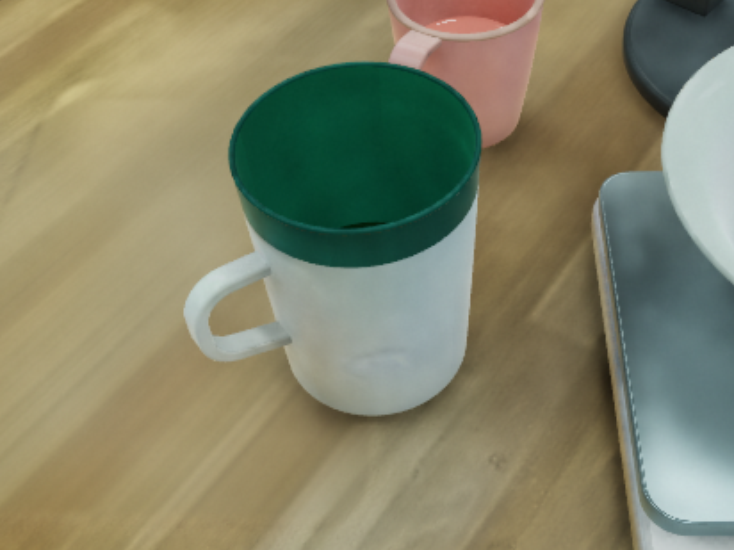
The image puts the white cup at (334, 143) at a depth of 0.351m.
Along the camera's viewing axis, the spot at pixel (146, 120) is 0.473m out.
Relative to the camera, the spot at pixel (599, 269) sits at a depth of 0.379m.
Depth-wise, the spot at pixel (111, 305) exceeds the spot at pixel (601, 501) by 0.069m.
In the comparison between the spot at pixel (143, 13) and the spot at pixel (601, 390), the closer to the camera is the spot at pixel (601, 390).
